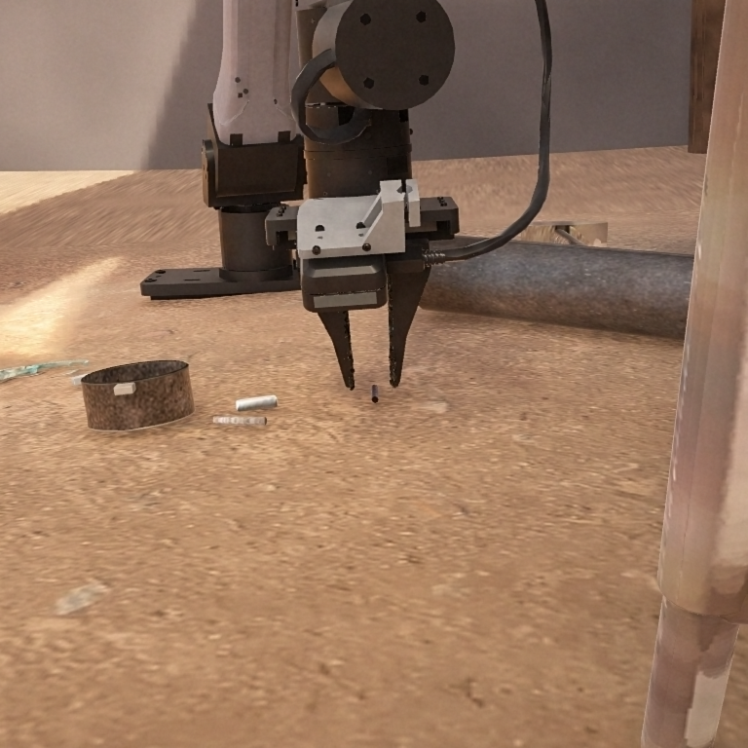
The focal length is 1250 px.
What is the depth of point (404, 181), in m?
0.664
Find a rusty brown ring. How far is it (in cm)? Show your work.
Location: (114, 405)
Opposite edges: (84, 404), (191, 388)
Size in the image = sqrt((191 - 84)^2 + (404 - 388)^2) = 108 px
Real size ≈ 5.8 cm
Distance from the camera = focal length * real size / size in the image = 1250 * 5.8 / 108 = 67.1 cm
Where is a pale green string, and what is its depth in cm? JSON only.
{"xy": [16, 372], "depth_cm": 87.1}
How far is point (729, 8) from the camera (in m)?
0.236
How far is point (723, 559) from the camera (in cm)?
28.2
